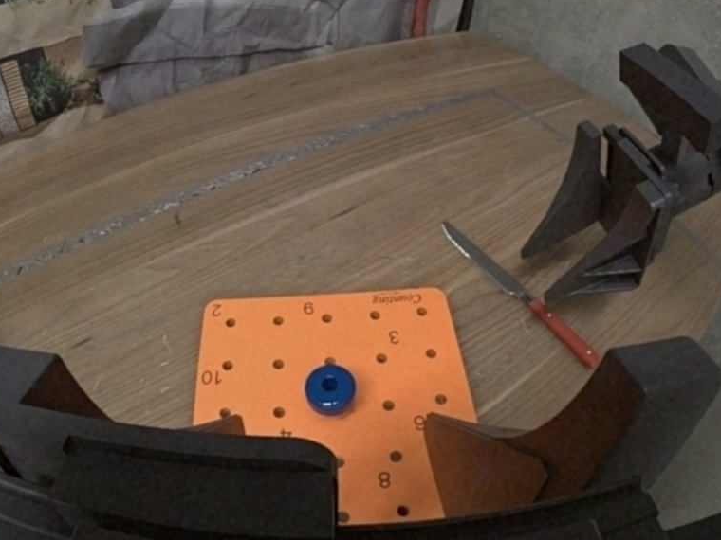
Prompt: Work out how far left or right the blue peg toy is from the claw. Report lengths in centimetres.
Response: left: 0.5 cm

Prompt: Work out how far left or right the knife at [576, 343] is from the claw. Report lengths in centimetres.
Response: right: 21.0 cm

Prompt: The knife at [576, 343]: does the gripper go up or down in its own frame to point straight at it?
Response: down

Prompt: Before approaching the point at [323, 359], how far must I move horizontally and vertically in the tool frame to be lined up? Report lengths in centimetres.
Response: left: 0.7 cm, then down: 9.1 cm

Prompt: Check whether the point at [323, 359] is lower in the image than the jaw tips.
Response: no

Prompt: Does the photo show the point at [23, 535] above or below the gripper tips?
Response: below

